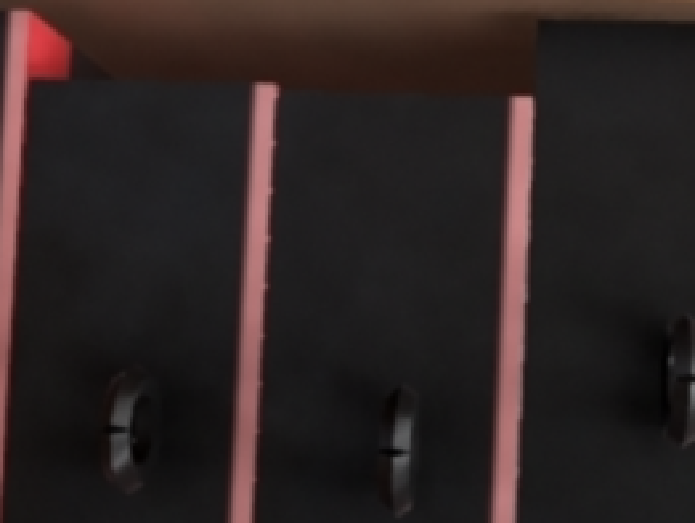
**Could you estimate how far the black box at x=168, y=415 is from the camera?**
14.6cm

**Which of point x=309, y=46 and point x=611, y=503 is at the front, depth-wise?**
point x=611, y=503

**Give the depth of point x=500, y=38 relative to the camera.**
16.0cm

